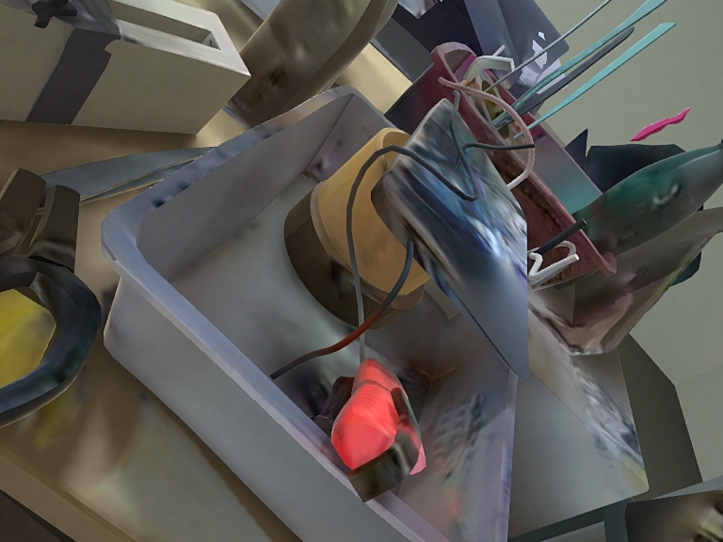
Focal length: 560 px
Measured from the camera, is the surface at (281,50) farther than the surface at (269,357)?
Yes.
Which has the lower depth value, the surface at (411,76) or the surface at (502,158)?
The surface at (502,158).
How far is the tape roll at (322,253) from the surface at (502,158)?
26.5 centimeters.
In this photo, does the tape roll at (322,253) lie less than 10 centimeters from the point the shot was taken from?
No.
